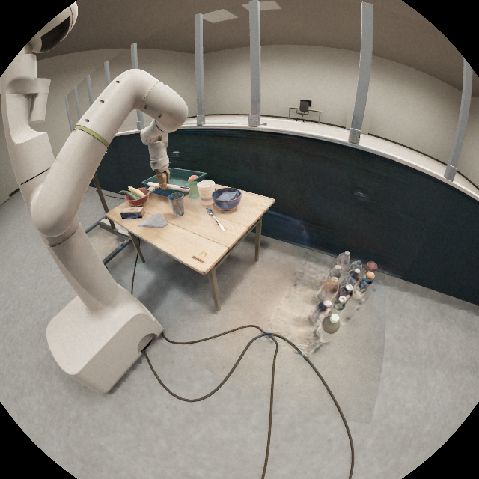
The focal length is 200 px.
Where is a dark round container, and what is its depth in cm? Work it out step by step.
Pixel: (229, 206)
Opposite edges: (212, 199), (240, 199)
Apparent size = 240 − 212 = 28 px
Real size ≈ 13.0 cm
Depth = focal length × real size ÷ apparent size = 200 × 13.0 ÷ 28 = 92.9 cm
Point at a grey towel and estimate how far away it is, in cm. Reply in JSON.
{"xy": [153, 220], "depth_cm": 89.3}
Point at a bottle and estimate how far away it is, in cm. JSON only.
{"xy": [331, 323], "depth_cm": 77.9}
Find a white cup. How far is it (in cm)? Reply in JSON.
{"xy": [203, 193], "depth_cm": 94.1}
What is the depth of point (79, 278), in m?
0.52
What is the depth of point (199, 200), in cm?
103.9
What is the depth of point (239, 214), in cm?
92.8
